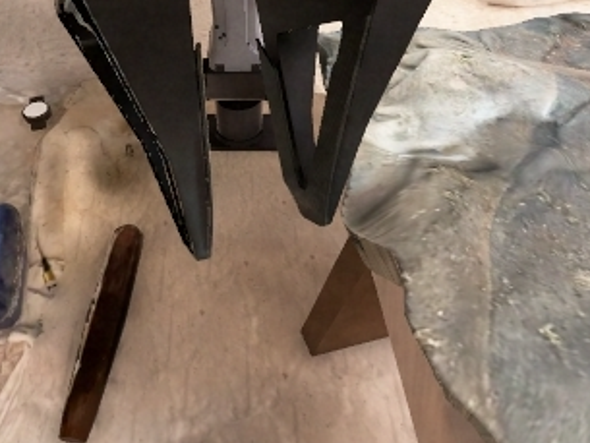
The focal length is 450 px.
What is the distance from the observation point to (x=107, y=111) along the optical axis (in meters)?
0.641

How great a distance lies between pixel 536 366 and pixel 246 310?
1.127 ft

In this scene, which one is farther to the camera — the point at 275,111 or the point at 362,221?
the point at 362,221

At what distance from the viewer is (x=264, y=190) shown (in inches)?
22.53

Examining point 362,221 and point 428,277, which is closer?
point 428,277

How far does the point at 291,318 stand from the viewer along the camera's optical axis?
1.534ft

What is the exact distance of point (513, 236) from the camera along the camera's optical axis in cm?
19.3

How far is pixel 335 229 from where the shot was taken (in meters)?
0.545

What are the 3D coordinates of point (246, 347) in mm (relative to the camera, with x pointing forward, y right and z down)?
(442, -52, 124)

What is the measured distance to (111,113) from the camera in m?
0.639

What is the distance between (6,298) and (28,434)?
0.133 meters

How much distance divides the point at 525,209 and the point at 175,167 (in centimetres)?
15.6

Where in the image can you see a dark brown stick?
(97, 331)

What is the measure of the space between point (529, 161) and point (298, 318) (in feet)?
0.977

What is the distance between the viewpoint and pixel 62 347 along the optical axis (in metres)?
0.415

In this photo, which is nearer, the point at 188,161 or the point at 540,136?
the point at 188,161

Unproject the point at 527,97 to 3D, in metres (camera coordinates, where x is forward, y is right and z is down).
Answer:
(0.254, 0.111, -0.062)

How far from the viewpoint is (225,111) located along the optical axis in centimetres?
56.8
